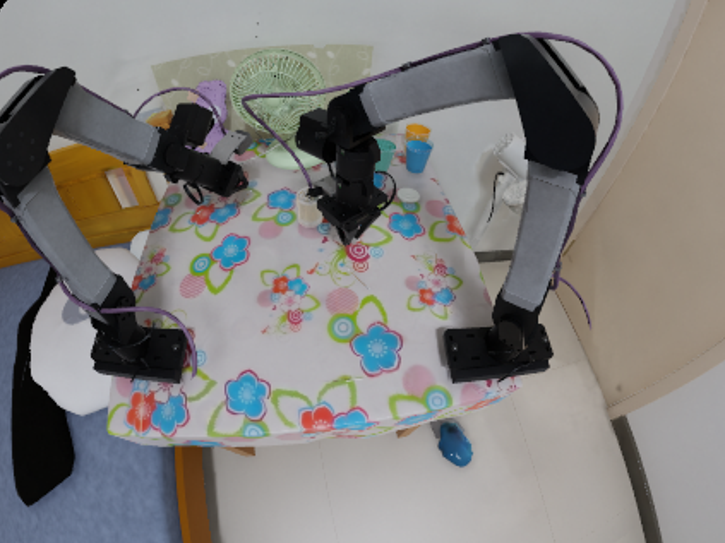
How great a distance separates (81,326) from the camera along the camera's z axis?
699 millimetres

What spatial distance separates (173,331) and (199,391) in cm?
10.6

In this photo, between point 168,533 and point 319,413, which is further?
point 168,533

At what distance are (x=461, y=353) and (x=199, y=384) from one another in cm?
42.8

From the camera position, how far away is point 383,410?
466mm

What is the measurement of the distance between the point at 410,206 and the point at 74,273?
0.676 m

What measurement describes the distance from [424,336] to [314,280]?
22.7 cm

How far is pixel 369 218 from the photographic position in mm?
517

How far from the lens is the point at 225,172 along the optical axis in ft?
1.808

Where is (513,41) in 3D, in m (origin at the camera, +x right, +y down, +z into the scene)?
(0.113, -0.181, 0.190)

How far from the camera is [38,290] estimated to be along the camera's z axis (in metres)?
0.848

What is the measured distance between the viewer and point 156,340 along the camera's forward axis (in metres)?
0.458

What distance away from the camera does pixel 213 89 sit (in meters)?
0.691

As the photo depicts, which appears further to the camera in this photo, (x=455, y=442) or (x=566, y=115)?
(x=455, y=442)

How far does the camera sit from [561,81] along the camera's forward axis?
186 mm

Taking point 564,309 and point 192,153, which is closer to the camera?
point 192,153

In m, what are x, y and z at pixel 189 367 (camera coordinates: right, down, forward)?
(-0.295, 0.159, 0.481)

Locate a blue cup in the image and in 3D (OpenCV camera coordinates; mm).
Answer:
[415, 158], at (134, -292, 796)
